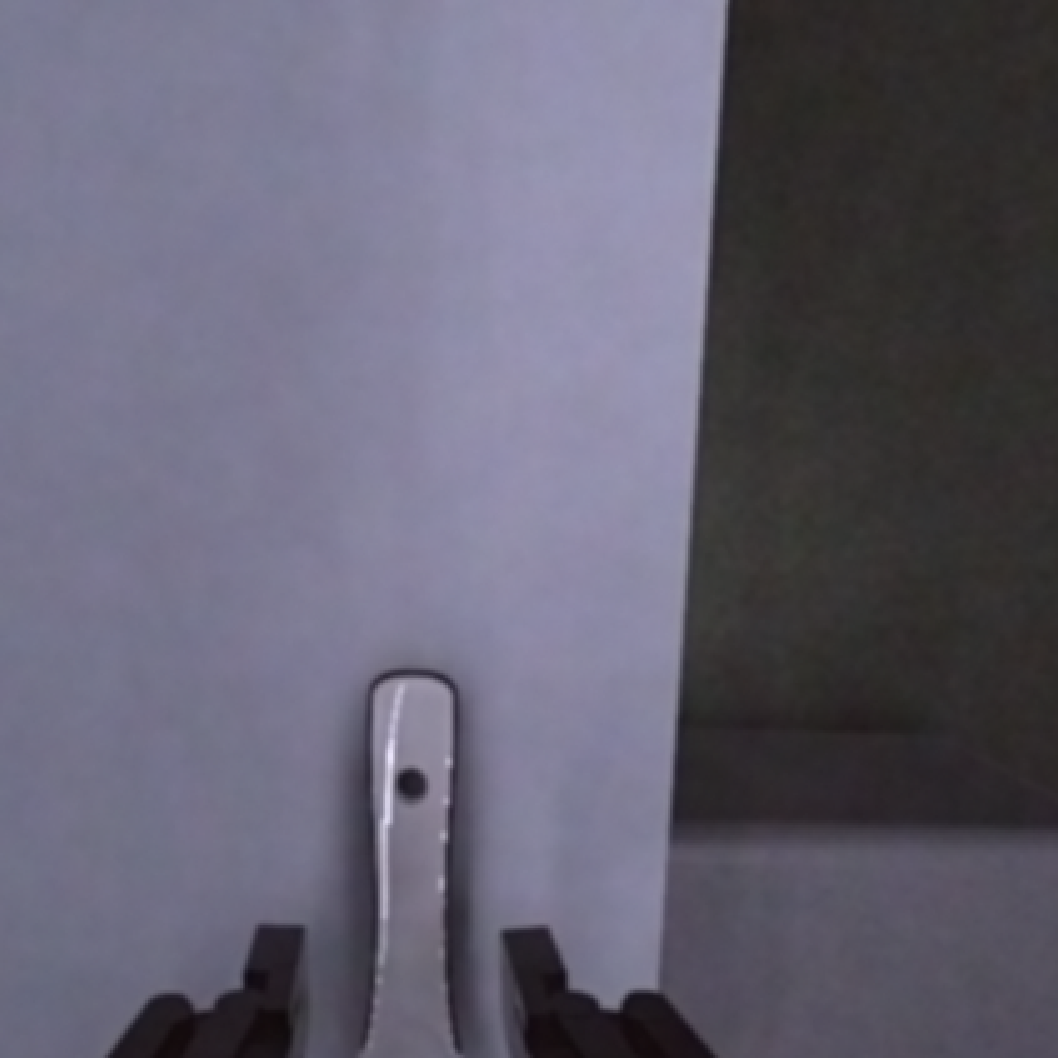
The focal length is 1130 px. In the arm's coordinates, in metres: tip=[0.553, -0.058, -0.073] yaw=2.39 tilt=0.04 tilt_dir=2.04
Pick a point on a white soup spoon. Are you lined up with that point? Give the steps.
White soup spoon: pixel (416, 701)
Spot straight below the gripper: (399, 935)
Gap right in the picture: about 0.003 m
Gap up in the picture: about 0.040 m
Picture right, in the arm's axes = (cos(yaw), sin(yaw)) = (cos(2.39), sin(2.39)) = (-0.731, 0.683)
Picture up, in the arm's axes = (-sin(yaw), cos(yaw)) = (-0.683, -0.731)
Move = gap right * picture right + gap up * picture up = 0.003 * (-0.731, 0.683) + 0.040 * (-0.683, -0.731) = (-0.030, -0.027) m
Goal = tip + move = (0.553, -0.058) + (-0.030, -0.027) = (0.523, -0.085) m
Distance to move = sqrt((-0.030)^2 + (-0.027)^2) = 0.040 m
Lined up (within 0.02 m)? 0.040 >= 0.02, so no
